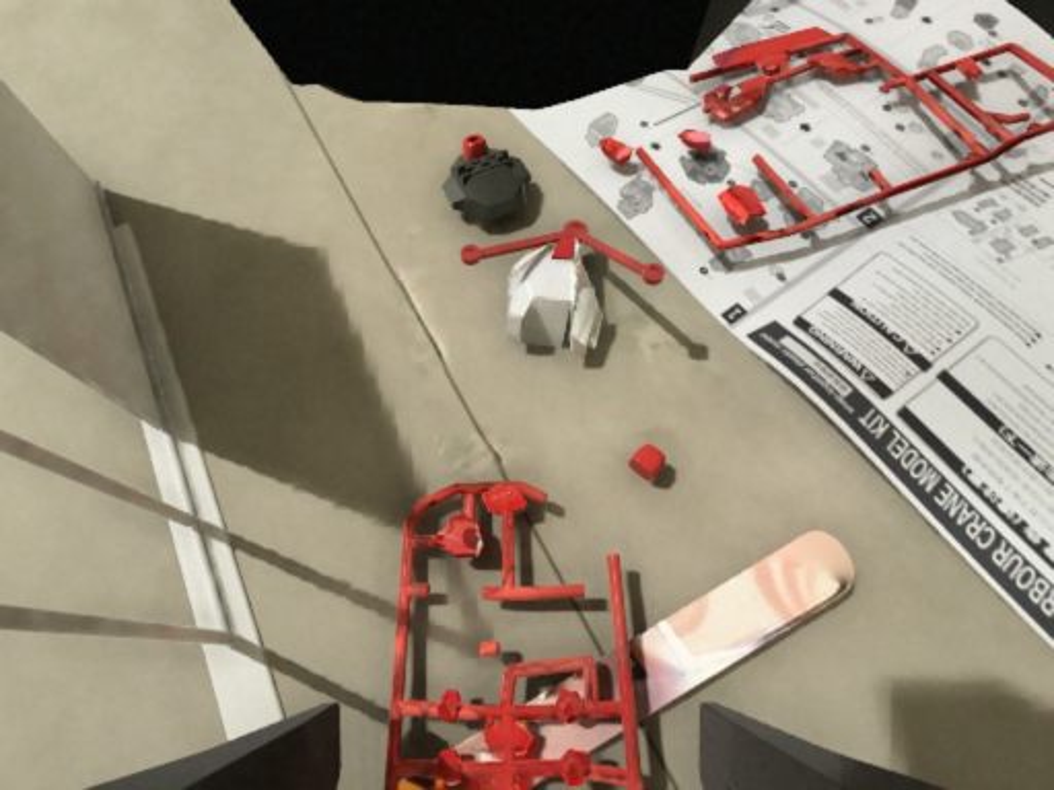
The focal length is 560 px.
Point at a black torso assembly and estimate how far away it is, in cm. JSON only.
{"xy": [499, 177], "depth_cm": 17.1}
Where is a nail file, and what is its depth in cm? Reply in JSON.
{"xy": [812, 556], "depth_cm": 13.1}
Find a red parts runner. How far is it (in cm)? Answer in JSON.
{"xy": [513, 737], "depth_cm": 11.0}
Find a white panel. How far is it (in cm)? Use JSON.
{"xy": [42, 233], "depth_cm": 13.3}
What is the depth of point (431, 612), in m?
0.129
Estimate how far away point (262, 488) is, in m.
0.142
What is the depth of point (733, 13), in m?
0.016
